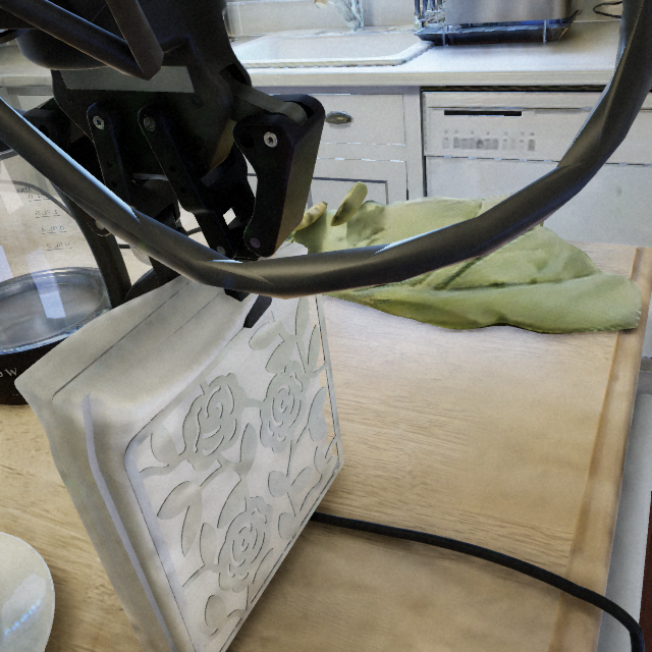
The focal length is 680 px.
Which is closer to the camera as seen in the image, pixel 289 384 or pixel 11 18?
pixel 11 18

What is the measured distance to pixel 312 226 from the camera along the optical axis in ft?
2.401

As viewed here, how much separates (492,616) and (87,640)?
0.708 ft

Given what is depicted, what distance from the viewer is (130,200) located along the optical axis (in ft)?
0.915

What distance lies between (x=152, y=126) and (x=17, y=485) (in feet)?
1.100

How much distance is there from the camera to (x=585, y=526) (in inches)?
15.85

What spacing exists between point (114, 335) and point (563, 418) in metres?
0.333

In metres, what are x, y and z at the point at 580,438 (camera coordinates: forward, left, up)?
(0.464, -0.173, -0.077)

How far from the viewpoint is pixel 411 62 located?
164.7 centimetres

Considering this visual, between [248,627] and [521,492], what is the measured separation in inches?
7.25

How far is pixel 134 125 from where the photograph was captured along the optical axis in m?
0.260

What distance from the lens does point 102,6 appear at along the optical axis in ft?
0.438

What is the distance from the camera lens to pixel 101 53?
0.415ft

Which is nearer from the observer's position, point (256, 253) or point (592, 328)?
point (256, 253)

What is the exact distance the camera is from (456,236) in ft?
0.309

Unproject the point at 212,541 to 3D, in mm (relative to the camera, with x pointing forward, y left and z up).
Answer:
(318, 53, -100)

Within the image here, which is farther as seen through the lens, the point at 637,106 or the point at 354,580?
the point at 354,580
